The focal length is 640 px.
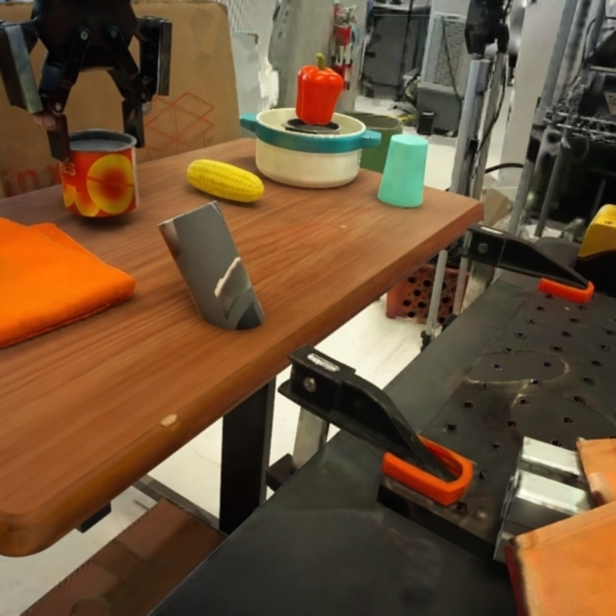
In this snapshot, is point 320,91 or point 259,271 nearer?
point 259,271

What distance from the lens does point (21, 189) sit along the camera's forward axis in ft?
2.080

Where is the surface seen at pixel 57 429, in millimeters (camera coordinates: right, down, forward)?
(-129, 62, 329)

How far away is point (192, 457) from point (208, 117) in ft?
2.681

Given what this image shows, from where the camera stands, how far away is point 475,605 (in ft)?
0.868

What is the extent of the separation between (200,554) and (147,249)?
2.444ft

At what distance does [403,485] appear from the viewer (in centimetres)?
30.5

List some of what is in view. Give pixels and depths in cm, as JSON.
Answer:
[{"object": "yellow corn cob", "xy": [204, 180], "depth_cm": 64.2}, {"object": "clamp", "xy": [345, 399], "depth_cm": 32.4}, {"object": "dark grey cylinder", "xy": [193, 252], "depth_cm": 41.5}]

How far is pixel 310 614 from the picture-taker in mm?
253

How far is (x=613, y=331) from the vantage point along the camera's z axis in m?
0.461

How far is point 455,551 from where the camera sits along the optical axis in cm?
28.8

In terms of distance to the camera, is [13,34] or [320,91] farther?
[320,91]

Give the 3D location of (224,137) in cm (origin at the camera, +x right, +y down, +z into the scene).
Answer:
(-11.5, -23.4, 87.9)

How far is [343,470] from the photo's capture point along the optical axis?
0.327 m

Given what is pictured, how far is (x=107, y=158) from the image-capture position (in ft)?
1.714

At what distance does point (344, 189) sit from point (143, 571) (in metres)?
0.737

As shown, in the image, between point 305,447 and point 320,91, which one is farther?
point 320,91

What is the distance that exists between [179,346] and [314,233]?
22.5cm
